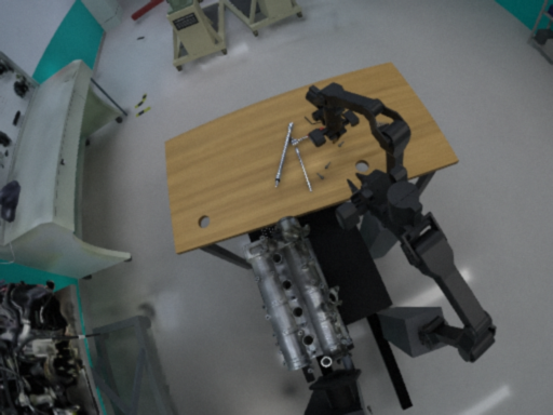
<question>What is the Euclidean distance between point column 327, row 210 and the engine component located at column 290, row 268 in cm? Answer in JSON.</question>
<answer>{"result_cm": 42}</answer>
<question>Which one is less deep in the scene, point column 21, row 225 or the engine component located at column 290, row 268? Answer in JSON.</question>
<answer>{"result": "engine component located at column 290, row 268"}</answer>
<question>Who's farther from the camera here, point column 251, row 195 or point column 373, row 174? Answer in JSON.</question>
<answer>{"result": "point column 251, row 195"}</answer>
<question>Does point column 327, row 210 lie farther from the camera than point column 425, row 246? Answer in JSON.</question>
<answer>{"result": true}</answer>
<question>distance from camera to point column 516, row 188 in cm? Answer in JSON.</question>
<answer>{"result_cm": 150}</answer>
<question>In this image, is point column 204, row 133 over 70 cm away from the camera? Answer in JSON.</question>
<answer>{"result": true}</answer>
